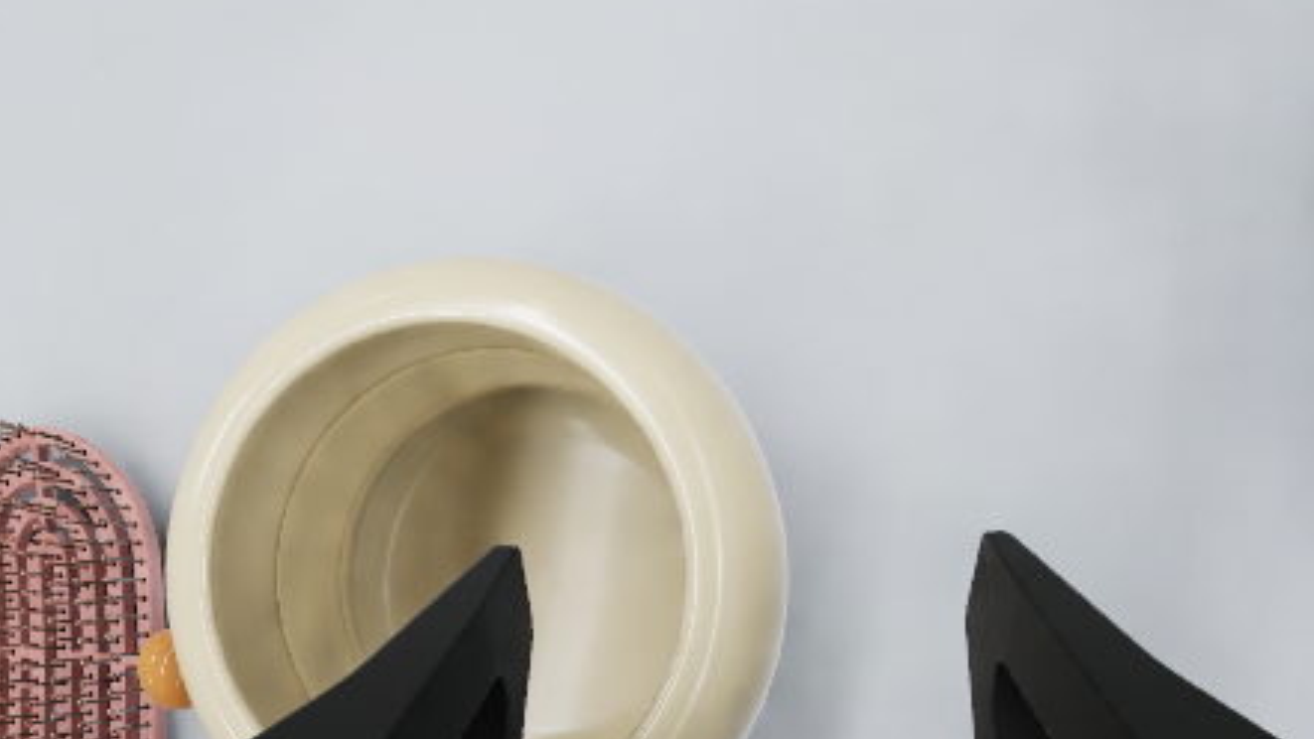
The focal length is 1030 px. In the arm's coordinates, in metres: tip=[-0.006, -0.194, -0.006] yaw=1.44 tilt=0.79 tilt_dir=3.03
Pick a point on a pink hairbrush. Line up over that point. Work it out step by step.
Pink hairbrush: at (19, 639)
Where the gripper would land: (750, 585)
Gap right in the image ≈ -0.198 m
Gap up in the image ≈ -0.025 m
Image right, in the arm's axes = (cos(yaw), sin(yaw)) = (cos(1.44), sin(1.44)) = (0.130, 0.991)
Image up, in the arm's axes = (-sin(yaw), cos(yaw)) = (-0.991, 0.130)
Move = gap right × image right + gap up × image up = -0.198 × (0.130, 0.991) + (-0.025) × (-0.991, 0.130) = (-0.001, -0.199) m
New position = tip + move = (-0.006, -0.194) + (-0.001, -0.199) = (-0.007, -0.393) m
Length of the move = √((-0.001)² + (-0.199)²) = 0.199 m
Lined up before the move (within 0.02 m)? 0.199 ≥ 0.02, so no
